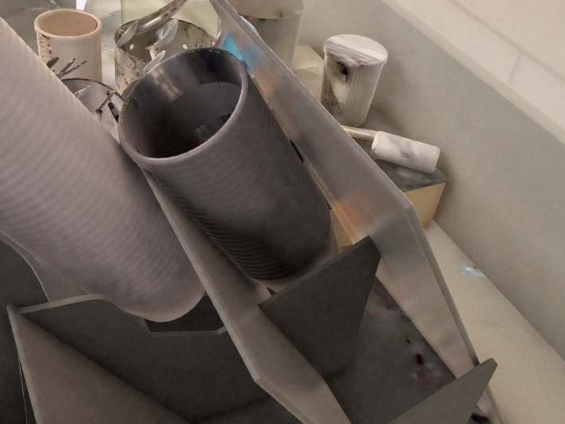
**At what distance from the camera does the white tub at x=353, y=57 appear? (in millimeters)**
686

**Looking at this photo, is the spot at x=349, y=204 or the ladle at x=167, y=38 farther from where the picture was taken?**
ladle at x=167, y=38

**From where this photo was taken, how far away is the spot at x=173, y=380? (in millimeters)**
458

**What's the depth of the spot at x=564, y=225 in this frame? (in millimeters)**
575

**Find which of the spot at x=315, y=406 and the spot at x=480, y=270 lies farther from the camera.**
spot at x=480, y=270

